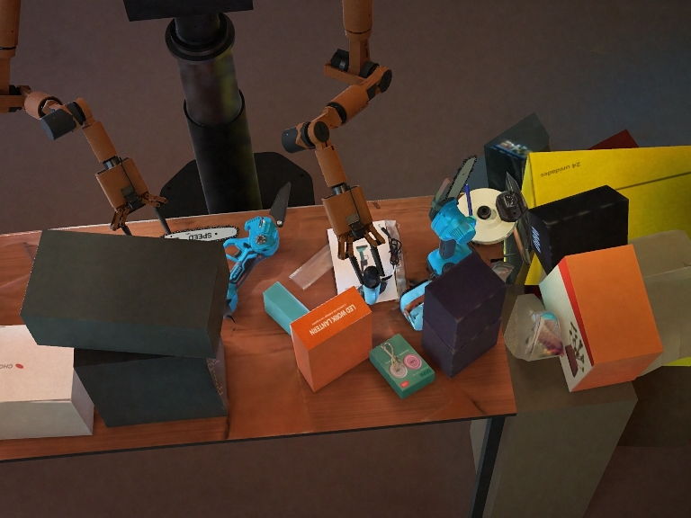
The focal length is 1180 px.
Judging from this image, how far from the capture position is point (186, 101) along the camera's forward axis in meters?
2.959

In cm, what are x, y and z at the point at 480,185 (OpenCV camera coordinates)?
(44.2, -24.1, 388.4)

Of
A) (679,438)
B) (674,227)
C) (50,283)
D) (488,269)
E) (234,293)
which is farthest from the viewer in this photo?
(679,438)

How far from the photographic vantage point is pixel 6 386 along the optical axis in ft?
7.929

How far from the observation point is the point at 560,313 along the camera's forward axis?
2.614m

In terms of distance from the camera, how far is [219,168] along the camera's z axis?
3.138 meters

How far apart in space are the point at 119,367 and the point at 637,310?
42.58 inches

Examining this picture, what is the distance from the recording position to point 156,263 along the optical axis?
226.0cm

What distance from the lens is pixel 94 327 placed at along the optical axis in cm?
222.8

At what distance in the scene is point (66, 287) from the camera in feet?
7.348

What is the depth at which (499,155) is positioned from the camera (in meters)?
3.466

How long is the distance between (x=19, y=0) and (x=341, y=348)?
3.427 feet

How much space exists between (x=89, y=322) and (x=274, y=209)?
2.130 feet

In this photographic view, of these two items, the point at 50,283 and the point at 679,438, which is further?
the point at 679,438

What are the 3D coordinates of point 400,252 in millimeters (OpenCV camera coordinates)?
(130, -16, 2778)

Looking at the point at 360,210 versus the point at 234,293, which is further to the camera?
the point at 234,293

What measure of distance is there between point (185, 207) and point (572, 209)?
1.374m
